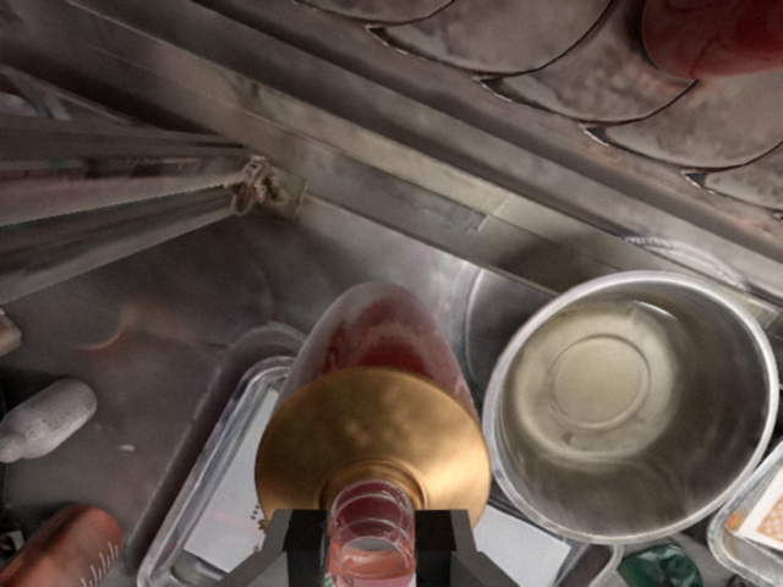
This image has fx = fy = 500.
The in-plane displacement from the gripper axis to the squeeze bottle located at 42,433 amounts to 0.226 meters to the left and 0.076 meters down.
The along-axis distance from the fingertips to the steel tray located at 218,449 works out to 0.217 meters.
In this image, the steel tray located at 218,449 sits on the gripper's left.
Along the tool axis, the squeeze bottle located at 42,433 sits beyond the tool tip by 0.174 meters.
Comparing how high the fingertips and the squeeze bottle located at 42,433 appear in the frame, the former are lower.
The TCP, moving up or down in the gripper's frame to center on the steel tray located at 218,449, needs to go 0.116 meters down.
